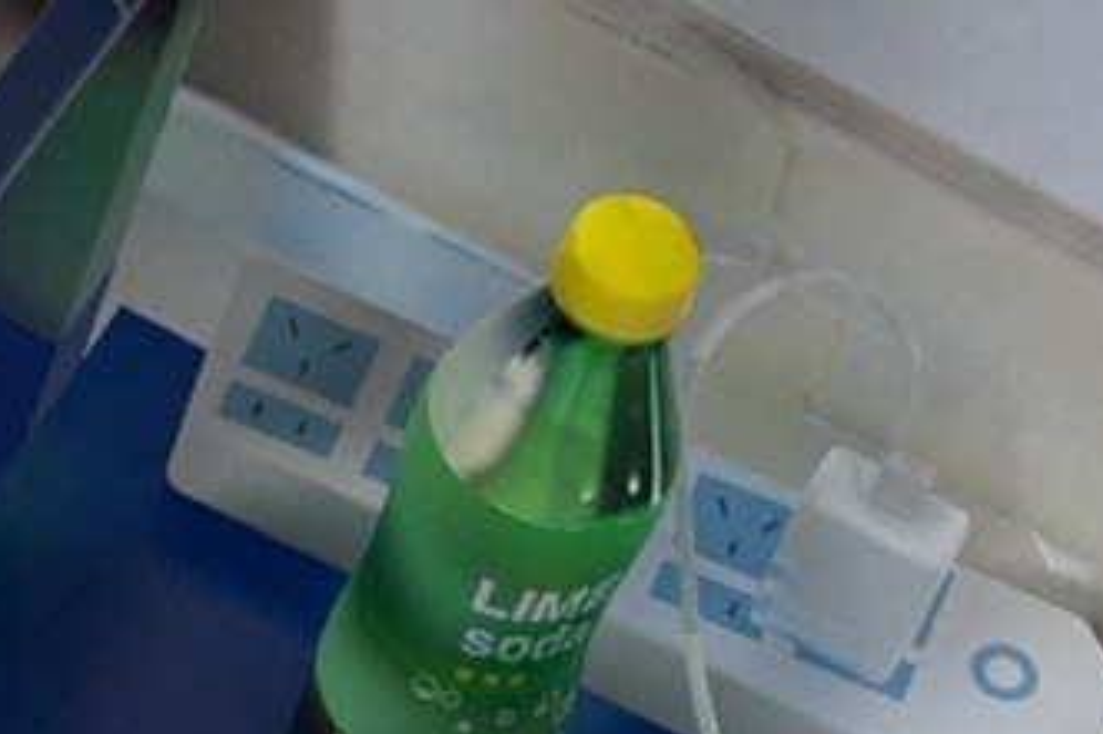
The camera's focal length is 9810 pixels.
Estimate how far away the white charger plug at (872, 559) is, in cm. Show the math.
Actual span ≈ 4.0 cm
Edge pixels: (791, 519), (936, 591)
Apparent span = sqrt((936 - 791)^2 + (591 - 519)^2) = 162 px
Distance = focal length * actual span / apparent span = 9810 * 4.0 / 162 = 242.2 cm
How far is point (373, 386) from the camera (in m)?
2.474
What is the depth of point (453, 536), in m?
2.302
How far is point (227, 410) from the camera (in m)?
2.458
